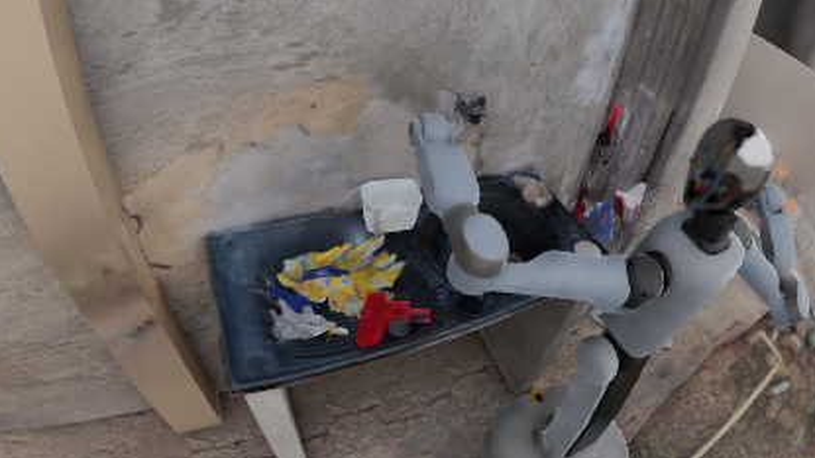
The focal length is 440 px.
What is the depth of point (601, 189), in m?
2.402
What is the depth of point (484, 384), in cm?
189.7
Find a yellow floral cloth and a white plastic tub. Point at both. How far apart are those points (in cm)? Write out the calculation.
Yellow floral cloth: at (344, 256), depth ≈ 135.5 cm
White plastic tub: at (383, 201), depth ≈ 138.5 cm
Offset in the image plane ≈ 20.9 cm
Depth offset = 138.5 − 135.5 = 3.0 cm
Total distance = √(offset in the image plane² + depth offset²) = √(20.9² + 3.0²) = 21.1 cm
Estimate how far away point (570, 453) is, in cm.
129.4
